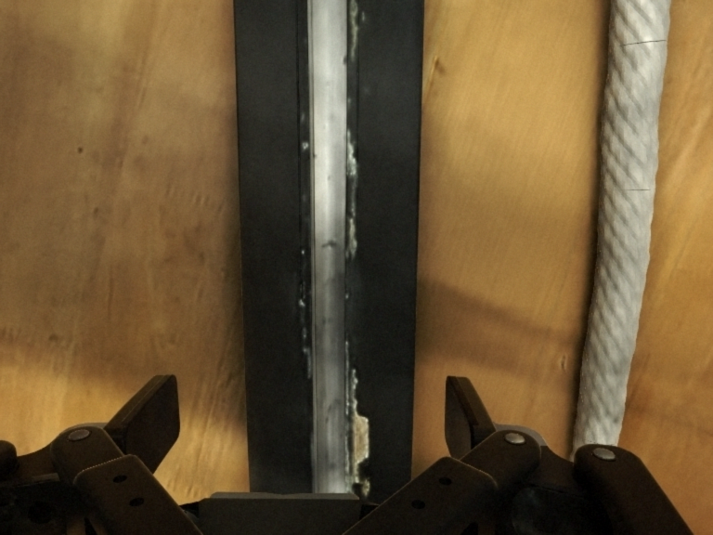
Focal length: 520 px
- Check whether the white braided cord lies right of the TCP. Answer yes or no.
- yes
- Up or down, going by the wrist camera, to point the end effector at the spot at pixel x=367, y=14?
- Nudge it up.
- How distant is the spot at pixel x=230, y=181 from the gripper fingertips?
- approx 3.6 inches
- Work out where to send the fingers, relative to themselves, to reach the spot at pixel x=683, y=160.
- It's 5.7 inches to the right, 3.1 inches up and 1.7 inches forward.
